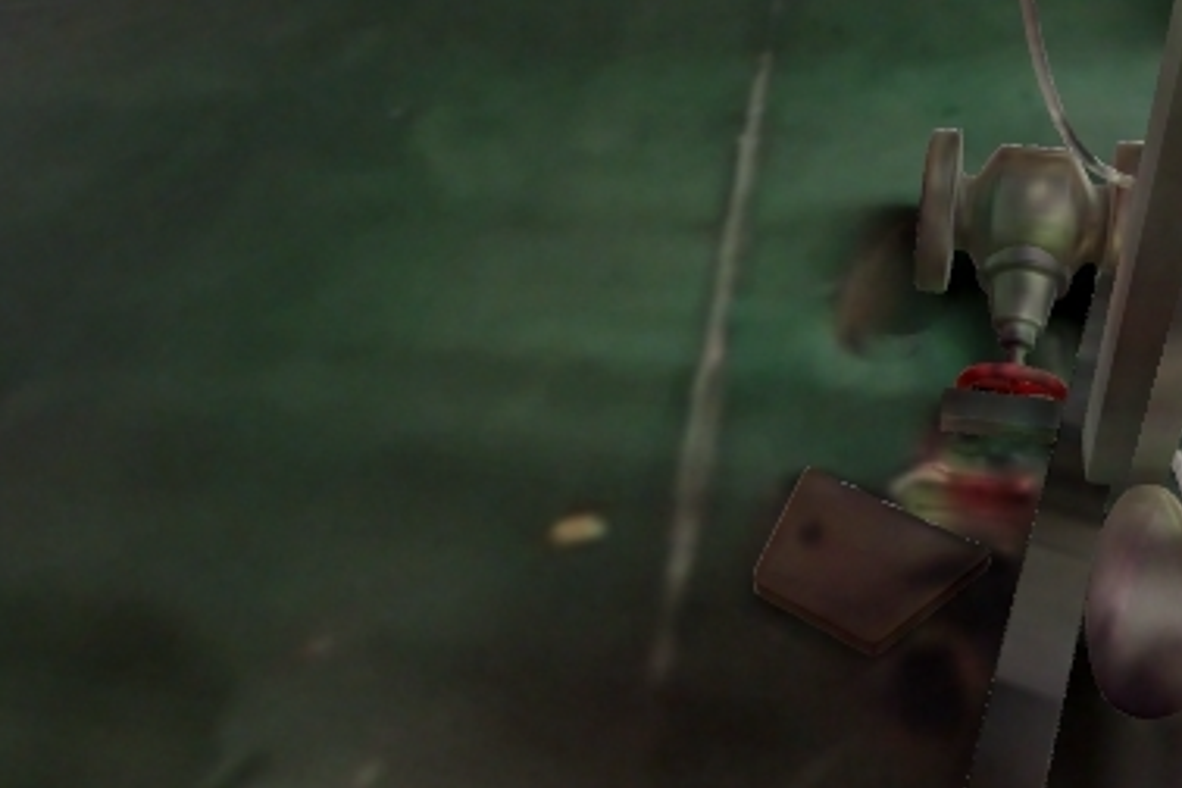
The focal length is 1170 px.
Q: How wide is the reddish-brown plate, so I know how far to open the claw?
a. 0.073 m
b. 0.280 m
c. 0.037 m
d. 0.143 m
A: d
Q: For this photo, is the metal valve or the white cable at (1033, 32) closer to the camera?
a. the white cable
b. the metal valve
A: a
